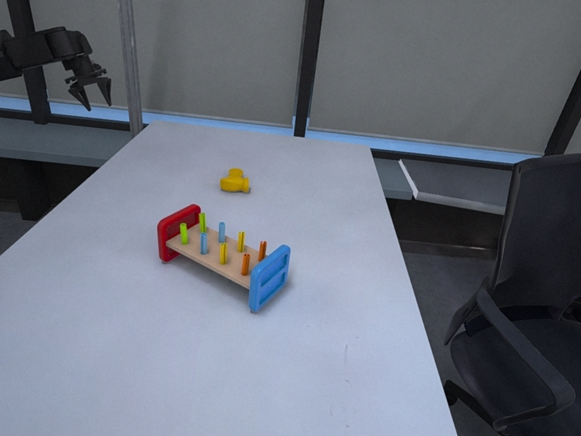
Looking at this photo, what's the depth of the yellow toy hammer at (x=232, y=181)?
A) 52 cm
B) 107 cm
B
I'd like the distance from the camera to the peg bench at (x=249, y=274).
A) 72 cm
B) 272 cm
C) 140 cm
D) 37 cm
A
distance from camera to the point at (x=29, y=119)?
A) 223 cm
B) 481 cm
A
Work out how far the point at (x=352, y=193) is from the camera's viewpoint.
A) 116 cm
B) 189 cm
C) 308 cm
A
